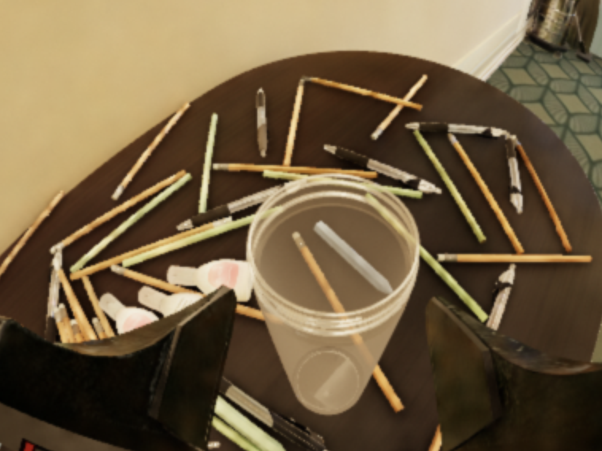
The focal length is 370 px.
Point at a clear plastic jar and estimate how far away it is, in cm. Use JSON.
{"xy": [348, 226], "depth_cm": 15.2}
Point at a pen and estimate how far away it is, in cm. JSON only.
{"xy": [293, 434], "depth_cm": 23.7}
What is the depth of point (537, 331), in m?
0.293
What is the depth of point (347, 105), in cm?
48.4
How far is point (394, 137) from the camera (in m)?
0.445
